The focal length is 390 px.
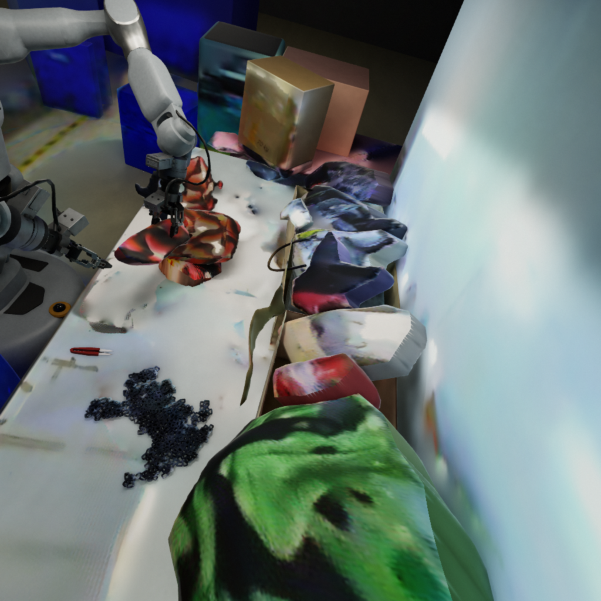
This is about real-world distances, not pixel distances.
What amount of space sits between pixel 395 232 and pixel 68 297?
47.59 inches

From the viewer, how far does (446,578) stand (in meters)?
0.473

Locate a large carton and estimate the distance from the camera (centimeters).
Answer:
[278, 125], 167.1 centimeters

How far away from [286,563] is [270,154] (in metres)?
1.622

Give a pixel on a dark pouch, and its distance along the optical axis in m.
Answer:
(334, 286), 1.054 m

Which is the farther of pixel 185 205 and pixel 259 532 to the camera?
pixel 185 205

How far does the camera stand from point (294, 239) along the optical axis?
4.061 feet

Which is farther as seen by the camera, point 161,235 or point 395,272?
point 395,272

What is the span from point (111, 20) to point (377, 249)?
93.5cm

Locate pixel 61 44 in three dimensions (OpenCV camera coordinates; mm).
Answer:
(-632, -677, 1034)

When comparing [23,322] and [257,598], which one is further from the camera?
[23,322]

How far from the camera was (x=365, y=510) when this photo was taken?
54.4cm

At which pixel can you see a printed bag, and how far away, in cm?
[154,240], 112.5 cm

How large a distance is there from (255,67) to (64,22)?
77.1 centimetres

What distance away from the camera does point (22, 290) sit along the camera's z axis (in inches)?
56.04

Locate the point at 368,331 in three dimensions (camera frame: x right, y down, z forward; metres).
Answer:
(0.158, 0.071, 0.905)

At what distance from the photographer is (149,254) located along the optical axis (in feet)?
3.511

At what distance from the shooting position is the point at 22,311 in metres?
1.369

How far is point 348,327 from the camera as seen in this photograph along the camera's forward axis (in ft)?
3.043

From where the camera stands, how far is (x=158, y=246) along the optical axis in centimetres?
113.0
